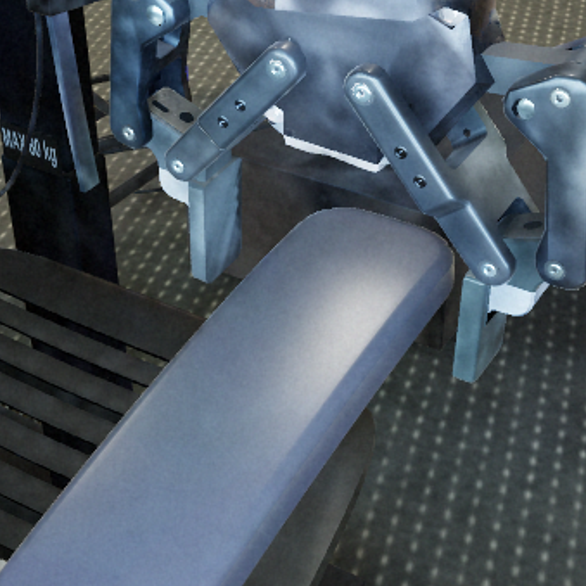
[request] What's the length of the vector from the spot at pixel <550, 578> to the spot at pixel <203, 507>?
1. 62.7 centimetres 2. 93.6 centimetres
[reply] 2
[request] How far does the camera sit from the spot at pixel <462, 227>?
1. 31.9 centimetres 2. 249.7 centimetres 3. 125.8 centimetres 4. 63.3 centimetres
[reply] 1
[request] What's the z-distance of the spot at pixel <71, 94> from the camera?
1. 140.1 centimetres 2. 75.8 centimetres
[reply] 2
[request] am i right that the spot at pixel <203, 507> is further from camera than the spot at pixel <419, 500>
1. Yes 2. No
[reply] 2
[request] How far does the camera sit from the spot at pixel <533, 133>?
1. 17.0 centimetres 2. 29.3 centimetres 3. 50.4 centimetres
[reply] 2
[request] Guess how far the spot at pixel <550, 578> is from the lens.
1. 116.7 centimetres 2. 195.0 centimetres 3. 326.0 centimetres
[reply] 1
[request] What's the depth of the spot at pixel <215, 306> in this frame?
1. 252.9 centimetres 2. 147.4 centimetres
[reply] 2
